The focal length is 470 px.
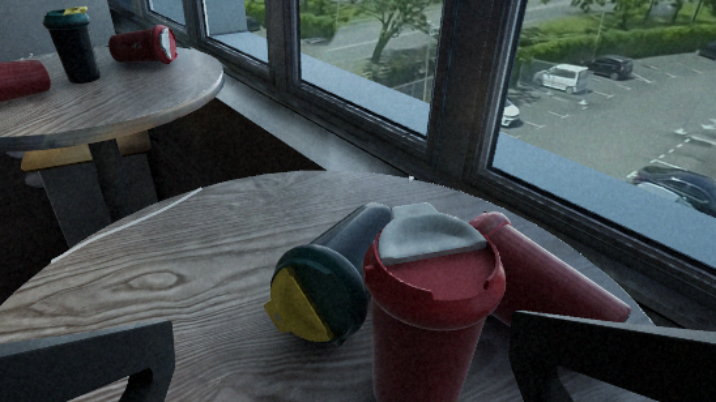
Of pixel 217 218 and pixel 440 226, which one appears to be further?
pixel 217 218

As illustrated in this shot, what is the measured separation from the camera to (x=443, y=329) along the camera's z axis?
10.29 inches

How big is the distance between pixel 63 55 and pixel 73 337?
1.066 meters

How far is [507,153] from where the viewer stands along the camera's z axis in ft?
3.864

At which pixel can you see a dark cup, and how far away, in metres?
(82,58), 0.947 metres

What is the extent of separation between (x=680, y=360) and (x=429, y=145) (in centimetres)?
74.8

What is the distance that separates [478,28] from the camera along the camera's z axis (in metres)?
0.663

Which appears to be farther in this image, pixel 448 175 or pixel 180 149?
pixel 180 149

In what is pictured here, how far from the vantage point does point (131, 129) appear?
0.816 m

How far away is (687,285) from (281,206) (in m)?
0.479

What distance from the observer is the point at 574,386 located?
0.368 meters

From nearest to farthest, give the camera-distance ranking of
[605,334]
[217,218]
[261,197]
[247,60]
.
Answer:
[605,334] < [217,218] < [261,197] < [247,60]

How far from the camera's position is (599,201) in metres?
0.992

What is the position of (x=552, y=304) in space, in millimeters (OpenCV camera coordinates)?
(147, 79, 360)

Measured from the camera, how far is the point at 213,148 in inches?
52.58

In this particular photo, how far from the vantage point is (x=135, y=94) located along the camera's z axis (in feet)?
3.001

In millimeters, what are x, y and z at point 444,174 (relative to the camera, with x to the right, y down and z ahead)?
(148, -46, 802)

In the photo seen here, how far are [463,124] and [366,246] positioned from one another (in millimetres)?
408

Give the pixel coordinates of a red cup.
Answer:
(457, 269)
